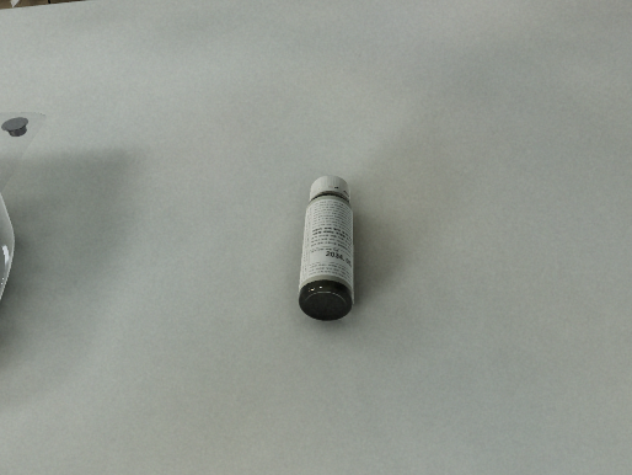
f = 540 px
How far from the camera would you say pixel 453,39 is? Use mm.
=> ~449 mm
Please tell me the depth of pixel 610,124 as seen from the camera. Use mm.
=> ~354 mm
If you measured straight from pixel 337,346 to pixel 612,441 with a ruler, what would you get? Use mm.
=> ~104 mm
